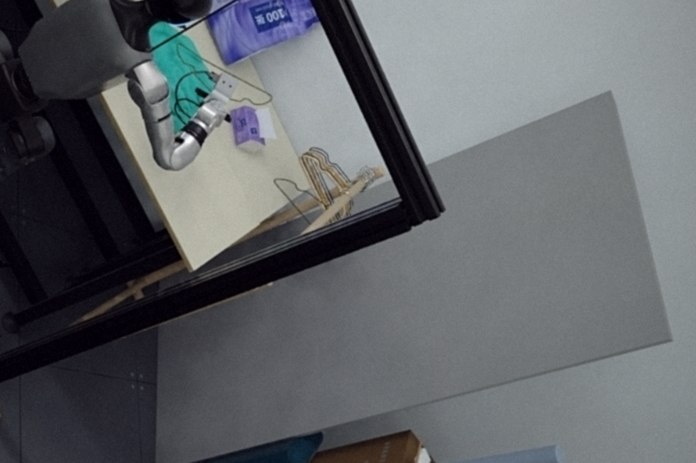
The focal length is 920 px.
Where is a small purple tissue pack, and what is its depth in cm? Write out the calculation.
Location: (249, 129)
Edge pixels: (246, 106), (258, 149)
Size in pixels = √((258 - 246)² + (149 - 106)²) = 45 px
Physical size ≈ 13.8 cm
Depth = focal length · physical size / size in pixels = 920 · 13.8 / 45 = 282.1 cm
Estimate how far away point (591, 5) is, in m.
2.593
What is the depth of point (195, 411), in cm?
320.8
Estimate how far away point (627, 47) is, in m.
2.594
